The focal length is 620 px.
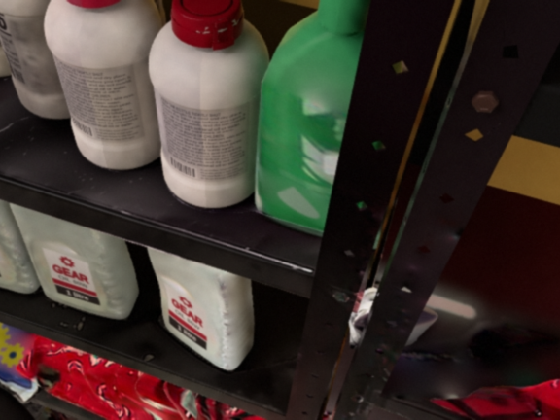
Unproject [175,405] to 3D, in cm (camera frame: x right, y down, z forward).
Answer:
(-15.2, 28.5, 90.0)

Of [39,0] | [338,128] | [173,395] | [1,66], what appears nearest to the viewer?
[338,128]

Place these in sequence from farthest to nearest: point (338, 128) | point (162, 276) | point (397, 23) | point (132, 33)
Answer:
point (162, 276) → point (132, 33) → point (338, 128) → point (397, 23)

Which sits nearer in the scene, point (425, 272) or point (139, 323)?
point (425, 272)

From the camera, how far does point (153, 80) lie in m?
0.39

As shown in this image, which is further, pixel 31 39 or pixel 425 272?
pixel 31 39

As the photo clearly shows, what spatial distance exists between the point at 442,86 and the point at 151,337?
0.43 metres

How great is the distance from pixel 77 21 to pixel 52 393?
80.8 centimetres

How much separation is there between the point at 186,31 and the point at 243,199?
0.15 meters

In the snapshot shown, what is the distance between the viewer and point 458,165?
1.079 feet

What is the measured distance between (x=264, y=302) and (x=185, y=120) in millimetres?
412

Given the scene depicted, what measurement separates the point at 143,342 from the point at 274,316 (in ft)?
0.52

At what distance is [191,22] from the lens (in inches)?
13.94

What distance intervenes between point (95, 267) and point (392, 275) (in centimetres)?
35.4

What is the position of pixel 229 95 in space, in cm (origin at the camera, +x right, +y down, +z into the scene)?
(-3.0, -6.9, 37.7)

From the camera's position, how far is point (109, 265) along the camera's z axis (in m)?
0.65

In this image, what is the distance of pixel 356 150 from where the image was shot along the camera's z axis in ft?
1.06

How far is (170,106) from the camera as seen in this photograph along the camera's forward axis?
0.39 metres

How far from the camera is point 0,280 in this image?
73.7 centimetres

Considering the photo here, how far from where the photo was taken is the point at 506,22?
26.0cm

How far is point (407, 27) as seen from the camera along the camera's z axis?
0.851 ft

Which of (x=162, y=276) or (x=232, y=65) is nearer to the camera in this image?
(x=232, y=65)

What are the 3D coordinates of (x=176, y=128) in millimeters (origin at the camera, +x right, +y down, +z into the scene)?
(-68, -53, 404)
